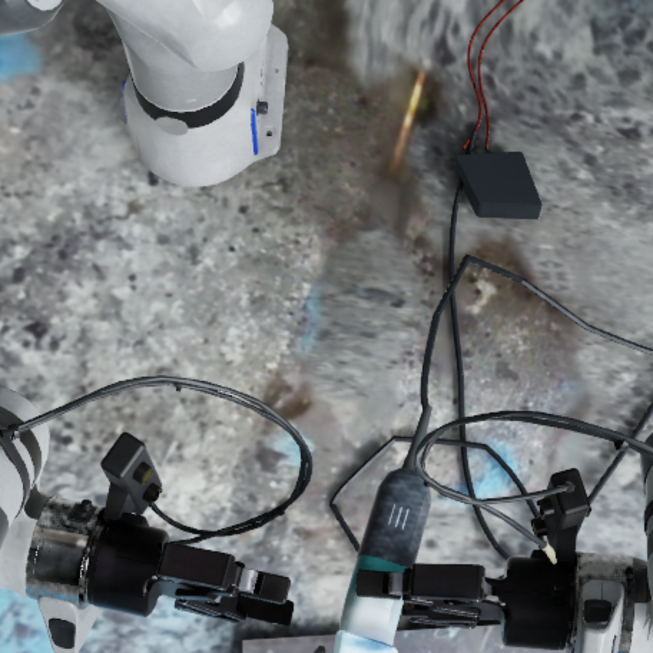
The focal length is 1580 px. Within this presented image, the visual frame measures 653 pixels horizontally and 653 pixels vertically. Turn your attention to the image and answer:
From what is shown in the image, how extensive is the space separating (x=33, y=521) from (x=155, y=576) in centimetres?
11.0

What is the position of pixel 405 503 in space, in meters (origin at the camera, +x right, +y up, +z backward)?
(0.066, -0.148, -1.318)

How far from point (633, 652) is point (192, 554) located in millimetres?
365

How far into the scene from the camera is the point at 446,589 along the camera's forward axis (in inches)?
49.28

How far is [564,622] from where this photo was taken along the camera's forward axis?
1.272 metres

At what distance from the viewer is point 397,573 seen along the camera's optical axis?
127.8 centimetres

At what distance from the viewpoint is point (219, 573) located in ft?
4.074

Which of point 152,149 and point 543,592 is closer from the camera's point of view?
point 543,592

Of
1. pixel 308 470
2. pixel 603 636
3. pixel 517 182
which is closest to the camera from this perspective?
pixel 603 636

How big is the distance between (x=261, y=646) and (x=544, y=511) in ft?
1.206

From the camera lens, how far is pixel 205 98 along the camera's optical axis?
1593 millimetres

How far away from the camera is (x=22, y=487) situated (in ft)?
4.077

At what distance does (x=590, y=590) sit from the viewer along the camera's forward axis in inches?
49.68

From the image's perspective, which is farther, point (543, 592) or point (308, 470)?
point (308, 470)

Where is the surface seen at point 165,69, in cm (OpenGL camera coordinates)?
(-15.6, 24.9, -153.6)

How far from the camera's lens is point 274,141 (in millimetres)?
1738

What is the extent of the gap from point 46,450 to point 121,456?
61 millimetres
